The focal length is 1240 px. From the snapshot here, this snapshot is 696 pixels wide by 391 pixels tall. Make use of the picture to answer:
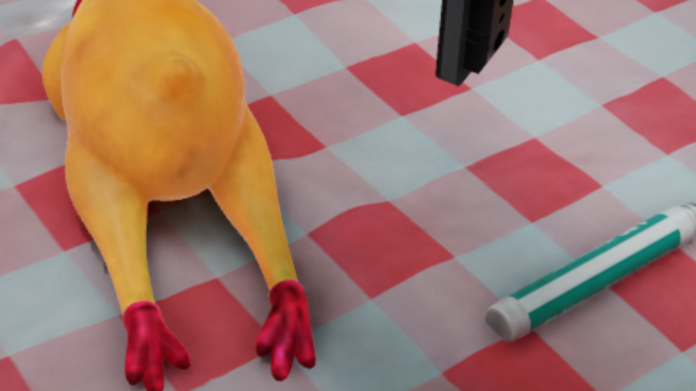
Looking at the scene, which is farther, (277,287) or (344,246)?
(344,246)

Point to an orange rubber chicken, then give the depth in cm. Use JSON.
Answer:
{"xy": [145, 89], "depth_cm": 44.1}

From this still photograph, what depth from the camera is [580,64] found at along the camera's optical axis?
0.58 metres

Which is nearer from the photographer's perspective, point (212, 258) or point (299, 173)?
point (212, 258)

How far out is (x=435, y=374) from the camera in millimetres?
429

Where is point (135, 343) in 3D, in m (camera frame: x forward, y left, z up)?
(0.414, 0.071, -0.050)

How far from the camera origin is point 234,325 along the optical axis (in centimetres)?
43.9

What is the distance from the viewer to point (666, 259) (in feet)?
1.59

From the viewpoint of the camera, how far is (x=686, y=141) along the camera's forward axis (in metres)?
0.54

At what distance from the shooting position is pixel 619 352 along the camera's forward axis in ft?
1.46

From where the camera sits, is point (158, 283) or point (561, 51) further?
point (561, 51)

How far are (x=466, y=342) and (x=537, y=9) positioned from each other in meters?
0.23

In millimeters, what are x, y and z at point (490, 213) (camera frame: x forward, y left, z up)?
(496, -57, -7)

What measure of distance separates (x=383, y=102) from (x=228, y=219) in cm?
10.4

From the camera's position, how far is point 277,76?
1.813 ft

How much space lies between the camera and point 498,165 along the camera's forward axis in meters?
0.52

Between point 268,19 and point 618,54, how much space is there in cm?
16.6

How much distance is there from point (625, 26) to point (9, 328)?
1.106ft
